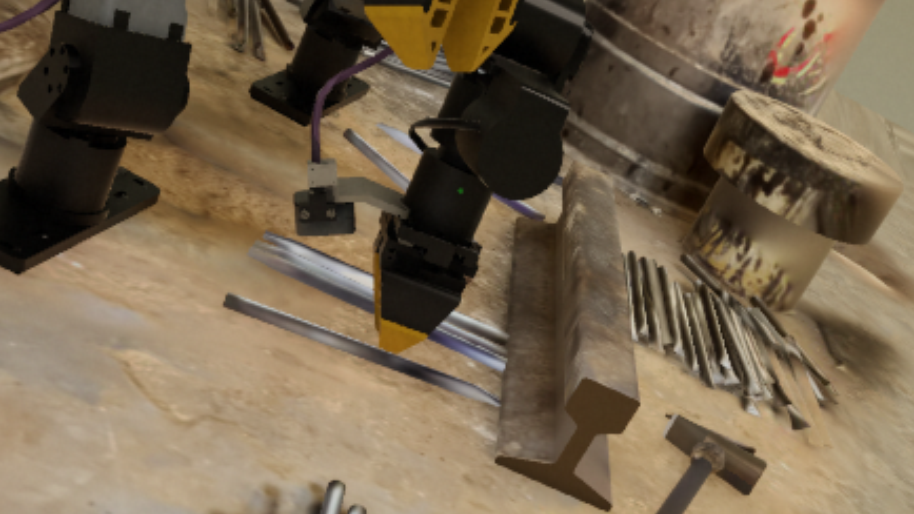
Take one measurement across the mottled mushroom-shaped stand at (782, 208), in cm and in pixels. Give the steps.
True span ≈ 23.4 cm
Opposite edges: (739, 296), (825, 124)
Span in the image = √((825 − 739)² + (296 − 124)²) = 192 px
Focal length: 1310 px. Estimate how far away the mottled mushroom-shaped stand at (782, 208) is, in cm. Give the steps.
Depth = focal length × true span ÷ span in the image = 1310 × 23.4 ÷ 192 = 159.7 cm
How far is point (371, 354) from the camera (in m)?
0.957
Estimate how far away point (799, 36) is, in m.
1.574
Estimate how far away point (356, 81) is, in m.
1.477
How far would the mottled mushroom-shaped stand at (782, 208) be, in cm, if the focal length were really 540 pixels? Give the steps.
Depth = focal length × true span ÷ span in the image = 540 × 23.4 ÷ 192 = 65.8 cm
